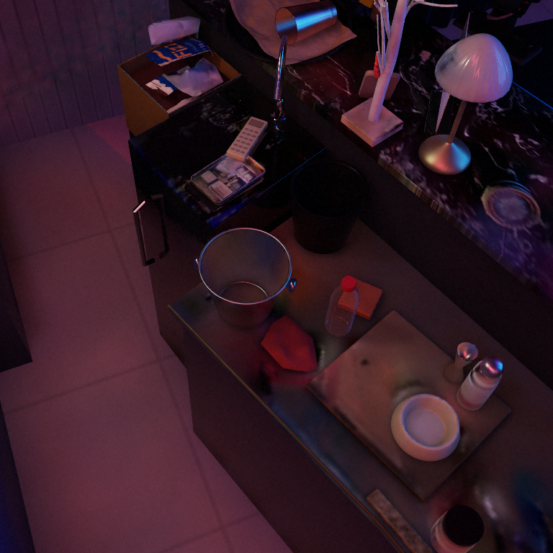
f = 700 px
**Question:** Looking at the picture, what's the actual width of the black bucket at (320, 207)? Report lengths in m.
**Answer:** ~0.16 m

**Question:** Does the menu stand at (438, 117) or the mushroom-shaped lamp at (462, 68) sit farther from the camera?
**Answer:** the menu stand

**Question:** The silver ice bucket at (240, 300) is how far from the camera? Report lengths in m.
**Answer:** ~1.61 m

